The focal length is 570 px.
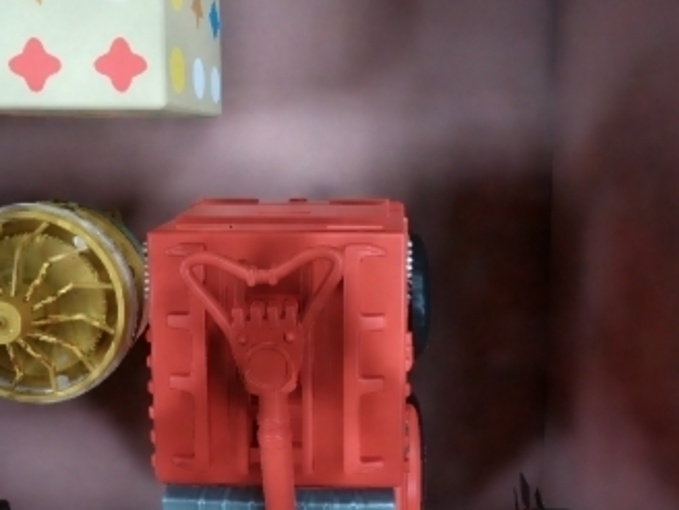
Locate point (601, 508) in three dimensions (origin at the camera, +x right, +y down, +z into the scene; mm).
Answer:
(59, 56, 134)

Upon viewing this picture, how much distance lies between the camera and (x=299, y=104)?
0.501ft

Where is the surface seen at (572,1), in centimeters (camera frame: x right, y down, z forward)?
(5.8, -6.4, 13.6)

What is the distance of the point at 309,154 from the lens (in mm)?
155

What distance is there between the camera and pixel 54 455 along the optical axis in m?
0.175

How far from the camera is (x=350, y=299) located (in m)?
0.093

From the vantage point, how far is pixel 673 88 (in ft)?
0.316

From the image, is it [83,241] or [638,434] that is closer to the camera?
[638,434]

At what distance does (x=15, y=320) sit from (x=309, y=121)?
0.283 feet

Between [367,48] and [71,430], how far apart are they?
0.141m

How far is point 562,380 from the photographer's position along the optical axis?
0.155 meters

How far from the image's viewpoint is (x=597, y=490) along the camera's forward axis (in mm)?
136

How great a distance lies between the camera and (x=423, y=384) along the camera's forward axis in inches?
6.63

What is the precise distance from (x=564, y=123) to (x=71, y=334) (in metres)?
0.136

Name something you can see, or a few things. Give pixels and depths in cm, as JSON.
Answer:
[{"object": "patterned cube", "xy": [90, 15], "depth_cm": 10.2}, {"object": "red toy vehicle", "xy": [326, 415], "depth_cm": 9.9}, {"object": "small yellow round toy", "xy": [32, 328], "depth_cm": 13.4}]

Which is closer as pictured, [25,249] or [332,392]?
[332,392]

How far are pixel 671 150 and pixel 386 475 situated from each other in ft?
0.247
